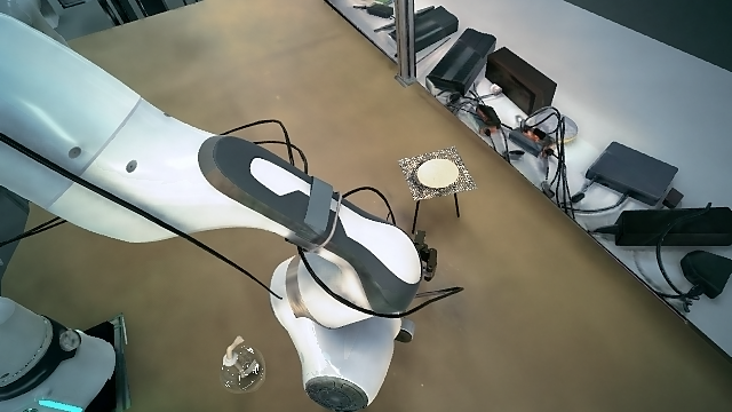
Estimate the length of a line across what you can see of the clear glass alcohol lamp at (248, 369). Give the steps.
Physical size ≈ 7.6 cm
Edges: (219, 369), (265, 369)
Apparent size = 265 - 219 = 46 px
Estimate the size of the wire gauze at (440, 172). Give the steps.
Physical size ≈ 12.4 cm
Edges: (406, 181), (466, 167)
Apparent size = √((466 - 406)² + (181 - 167)²) = 62 px
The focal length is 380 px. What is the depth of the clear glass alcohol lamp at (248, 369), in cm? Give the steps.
Depth = focal length × physical size / apparent size = 380 × 7.6 / 46 = 62.8 cm
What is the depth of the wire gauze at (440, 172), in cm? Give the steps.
Depth = focal length × physical size / apparent size = 380 × 12.4 / 62 = 76.0 cm
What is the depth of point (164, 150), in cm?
28.0
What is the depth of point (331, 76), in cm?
129.0
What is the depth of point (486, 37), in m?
1.27
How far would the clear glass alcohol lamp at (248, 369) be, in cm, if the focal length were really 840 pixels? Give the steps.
Depth = focal length × physical size / apparent size = 840 × 7.6 / 46 = 138.8 cm
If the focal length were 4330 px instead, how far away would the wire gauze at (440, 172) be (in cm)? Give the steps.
Depth = focal length × physical size / apparent size = 4330 × 12.4 / 62 = 866.0 cm
